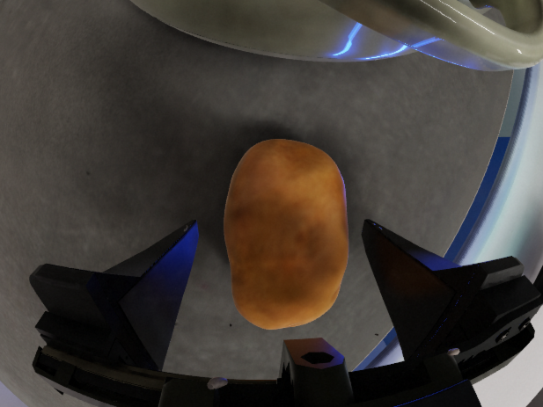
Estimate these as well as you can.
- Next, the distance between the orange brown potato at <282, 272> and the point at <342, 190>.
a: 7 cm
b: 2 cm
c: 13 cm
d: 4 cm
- d: 4 cm
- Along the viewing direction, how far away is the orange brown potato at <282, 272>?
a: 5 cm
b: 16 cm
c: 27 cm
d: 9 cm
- d: 9 cm
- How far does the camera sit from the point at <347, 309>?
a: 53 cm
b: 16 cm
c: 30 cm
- b: 16 cm
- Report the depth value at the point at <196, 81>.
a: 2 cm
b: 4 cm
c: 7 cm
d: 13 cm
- d: 13 cm
